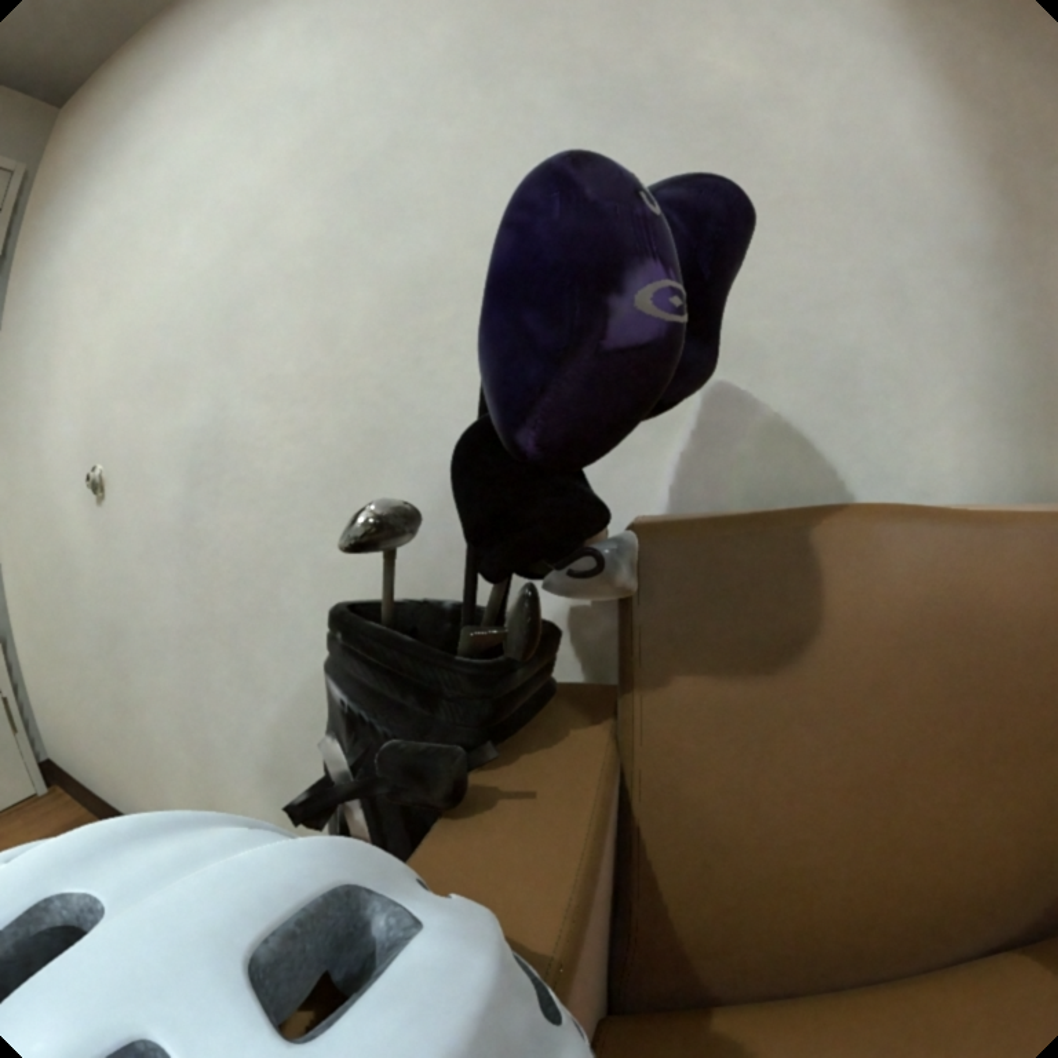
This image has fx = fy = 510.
Not the length, the width: how wide is the golf club seen at [522, 498] in centimeters?
Around 9.5 cm across.
